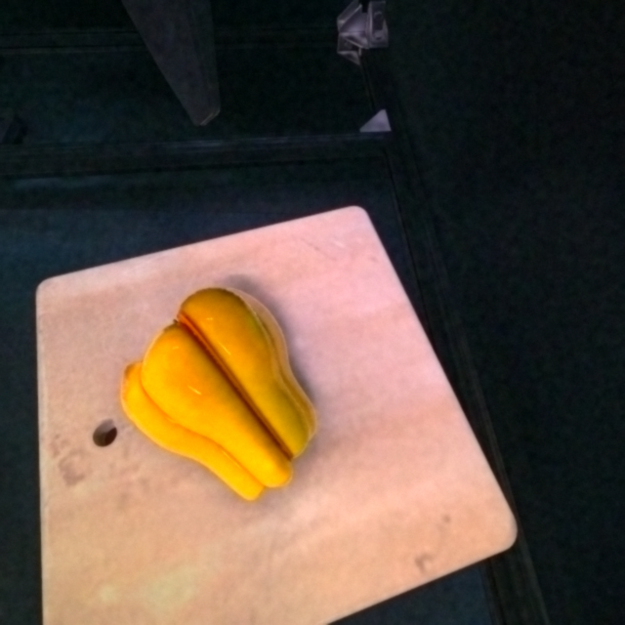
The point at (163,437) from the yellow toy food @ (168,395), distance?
Approximately 1.7 centimetres.
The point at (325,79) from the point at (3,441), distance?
Approximately 41.7 centimetres.
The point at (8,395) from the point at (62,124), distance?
Approximately 25.8 centimetres.
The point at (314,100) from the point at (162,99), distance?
Approximately 15.1 centimetres.
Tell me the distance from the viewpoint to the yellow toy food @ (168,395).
Approximately 9.8 centimetres.
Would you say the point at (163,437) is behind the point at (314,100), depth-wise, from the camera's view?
No.
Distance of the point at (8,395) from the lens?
Approximately 25.0 centimetres.
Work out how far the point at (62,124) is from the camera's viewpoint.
Approximately 36.2 centimetres.
